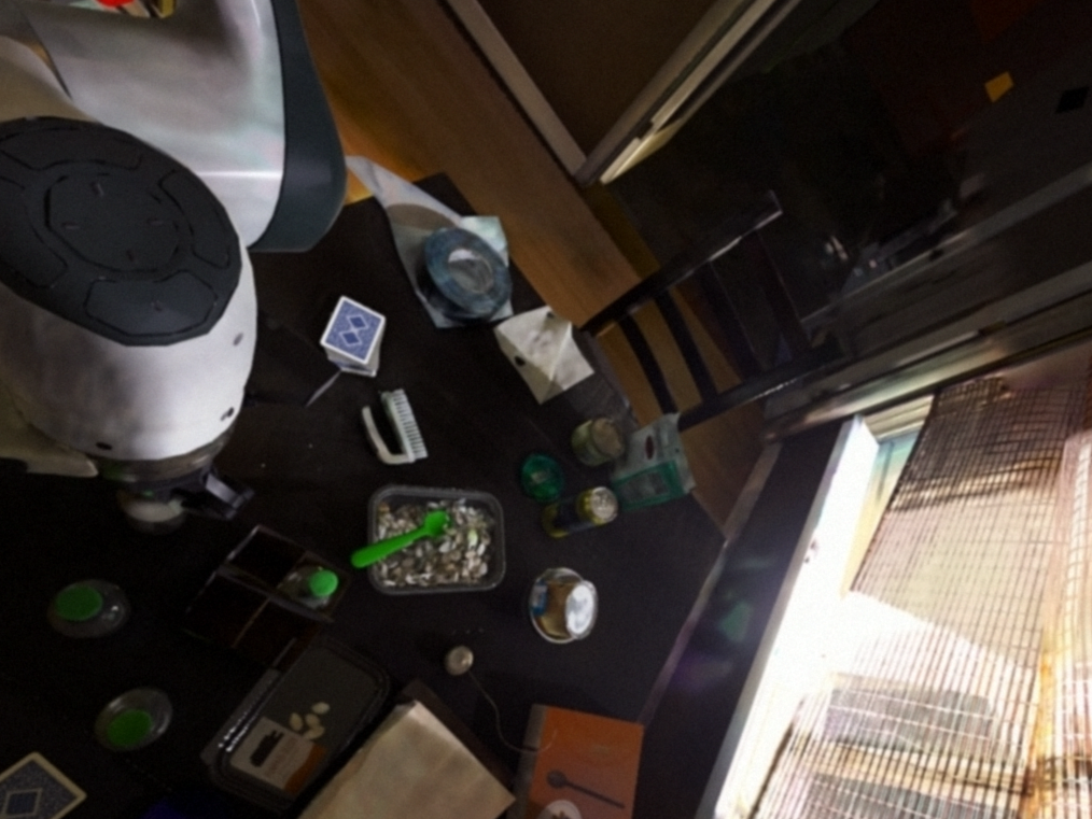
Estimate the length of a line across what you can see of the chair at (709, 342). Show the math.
Actual span ≈ 40.1 cm
Edge pixels: (671, 260), (738, 405)
Span in pixels = √((738 - 671)² + (405 - 260)²) = 160 px
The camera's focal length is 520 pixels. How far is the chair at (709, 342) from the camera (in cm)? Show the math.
Depth = focal length · actual span / span in pixels = 520 · 40.1 / 160 = 130.3 cm
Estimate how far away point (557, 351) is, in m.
1.000
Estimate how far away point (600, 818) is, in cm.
77.0
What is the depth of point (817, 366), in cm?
120.6
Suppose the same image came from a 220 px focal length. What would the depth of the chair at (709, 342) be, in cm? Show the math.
Depth = focal length · actual span / span in pixels = 220 · 40.1 / 160 = 55.1 cm
